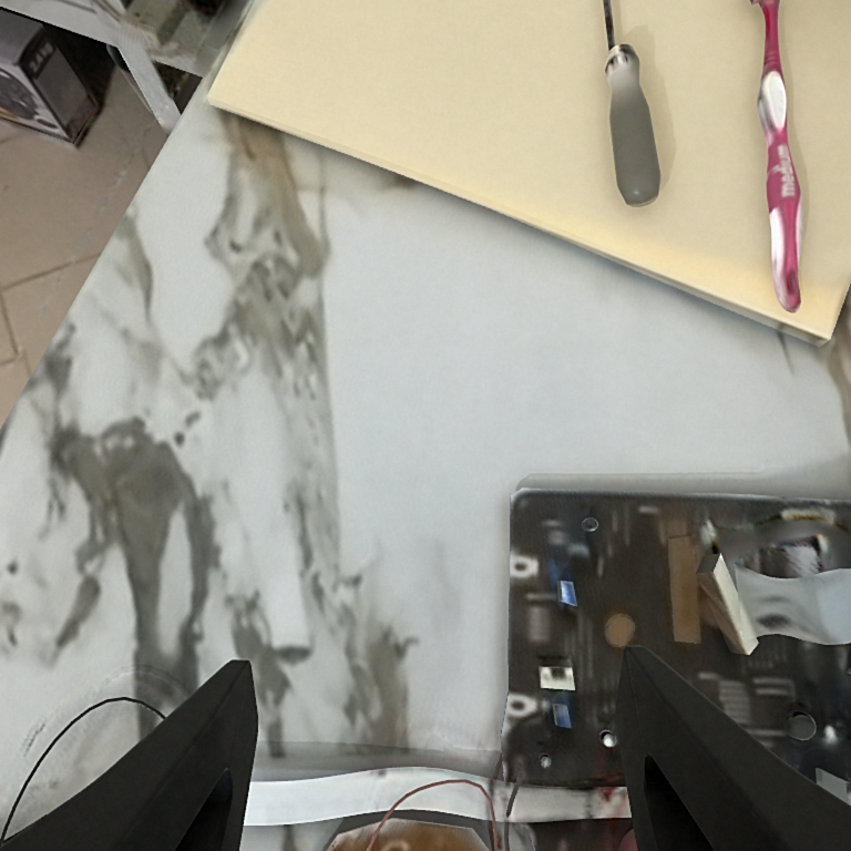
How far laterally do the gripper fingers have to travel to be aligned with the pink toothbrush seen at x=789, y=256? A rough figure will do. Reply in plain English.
Should be 15 cm to the right.
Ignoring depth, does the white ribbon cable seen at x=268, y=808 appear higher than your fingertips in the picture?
No.
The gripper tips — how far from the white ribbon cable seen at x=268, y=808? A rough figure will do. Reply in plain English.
About 19 cm straight-line.
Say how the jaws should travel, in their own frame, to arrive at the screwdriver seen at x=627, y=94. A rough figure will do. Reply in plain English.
Go 8 cm to the right, 7 cm up and 27 cm forward.
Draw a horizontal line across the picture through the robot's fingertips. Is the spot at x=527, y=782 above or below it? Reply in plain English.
In the picture, the spot at x=527, y=782 is below the robot's fingertips.
